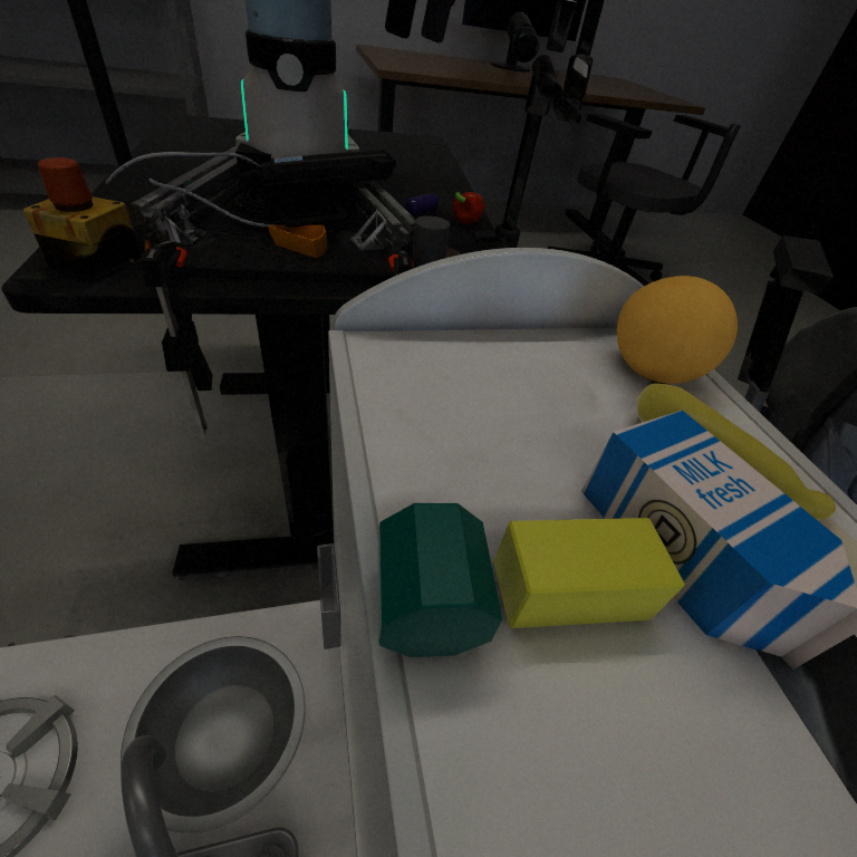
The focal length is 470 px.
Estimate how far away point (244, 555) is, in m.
1.043
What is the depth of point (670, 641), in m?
0.179
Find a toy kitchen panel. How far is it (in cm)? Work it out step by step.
Location: (460, 282)
Edge pixels: (487, 250), (489, 329)
Span in the image = √((489 − 487)² + (329 − 250)²) = 79 px
Physical span ≈ 5.5 cm
Depth = focal length × physical span ÷ span in the image = 470 × 5.5 ÷ 79 = 32.7 cm
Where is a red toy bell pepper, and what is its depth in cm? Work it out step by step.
Location: (468, 204)
Edge pixels: (453, 208), (485, 208)
Span in the image = 485 − 453 = 32 px
Physical span ≈ 5.4 cm
Depth = focal length × physical span ÷ span in the image = 470 × 5.4 ÷ 32 = 79.3 cm
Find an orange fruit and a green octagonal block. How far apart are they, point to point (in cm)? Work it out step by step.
Orange fruit: at (672, 317), depth ≈ 26.9 cm
Green octagonal block: at (437, 547), depth ≈ 15.1 cm
Gap across the image ≈ 16.9 cm
Depth gap = 26.9 − 15.1 = 11.8 cm
Distance = √(gap across the image² + depth gap²) = √(16.9² + 11.8²) = 20.6 cm
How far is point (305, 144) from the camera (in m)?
0.687
